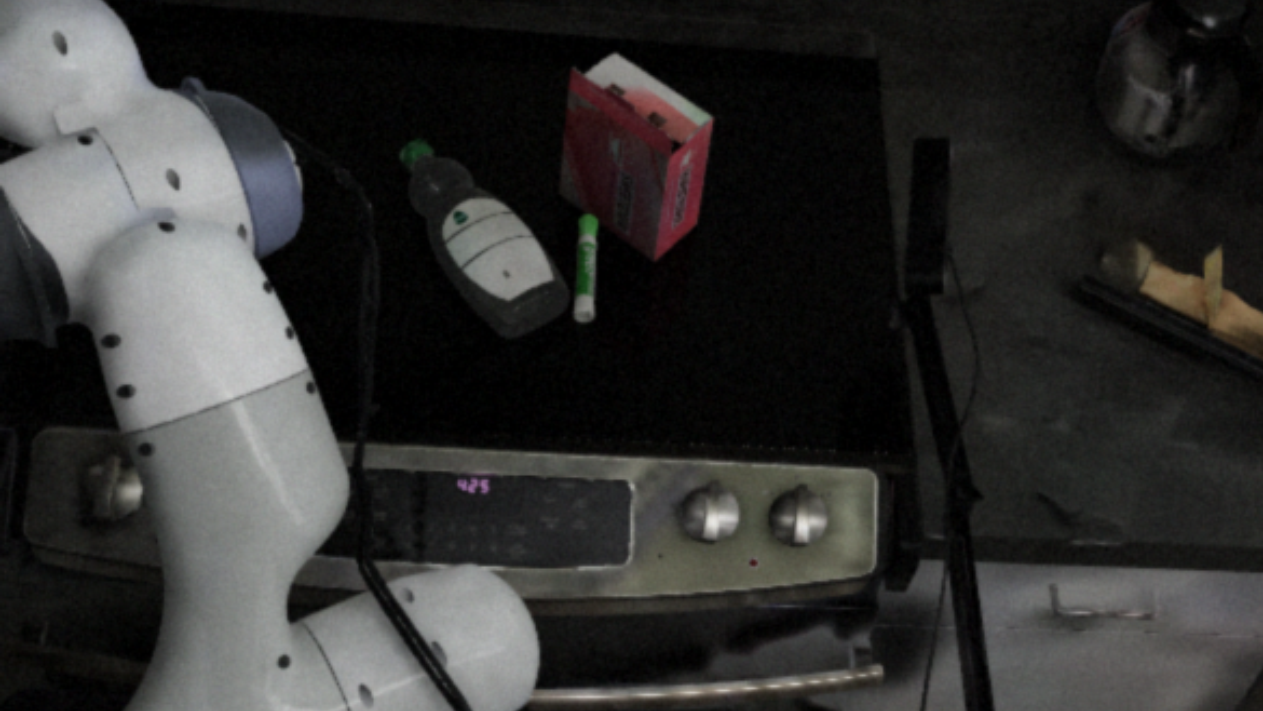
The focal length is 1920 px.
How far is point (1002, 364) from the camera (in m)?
1.824
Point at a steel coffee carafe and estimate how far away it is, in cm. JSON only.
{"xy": [1194, 44], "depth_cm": 194.0}
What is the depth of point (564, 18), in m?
2.044
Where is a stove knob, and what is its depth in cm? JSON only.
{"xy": [104, 491], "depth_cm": 157.6}
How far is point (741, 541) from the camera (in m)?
1.691
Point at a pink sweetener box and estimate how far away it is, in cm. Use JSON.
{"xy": [663, 141], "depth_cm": 171.9}
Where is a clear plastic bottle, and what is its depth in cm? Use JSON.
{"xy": [463, 217], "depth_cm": 177.1}
